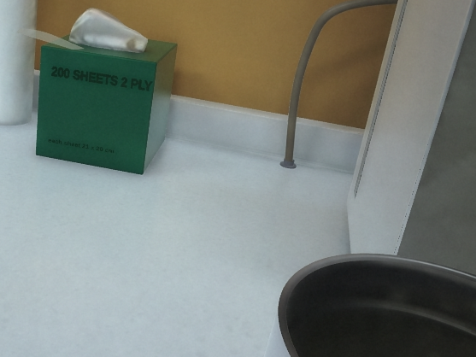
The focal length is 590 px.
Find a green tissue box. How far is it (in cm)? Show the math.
Pixel: (84, 76)
Endpoints: (80, 163), (101, 10)
Apparent span = √((101 - 80)² + (163 - 10)²) = 154 px
Physical span ≈ 15.5 cm
Distance = focal length × physical span / apparent span = 590 × 15.5 / 154 = 59.4 cm
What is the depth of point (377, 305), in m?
0.166
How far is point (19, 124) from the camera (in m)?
0.691
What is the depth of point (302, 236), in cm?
51.1
